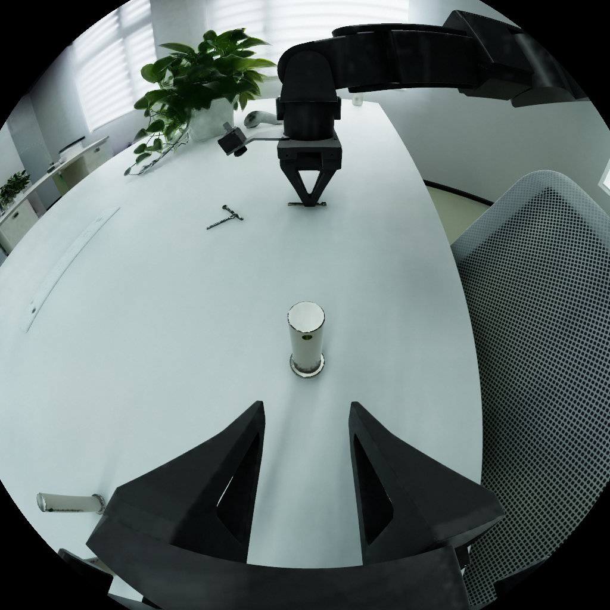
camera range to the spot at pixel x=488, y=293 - 21.0cm
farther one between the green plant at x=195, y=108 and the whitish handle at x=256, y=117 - the whitish handle
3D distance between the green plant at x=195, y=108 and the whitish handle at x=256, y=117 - 21.3cm
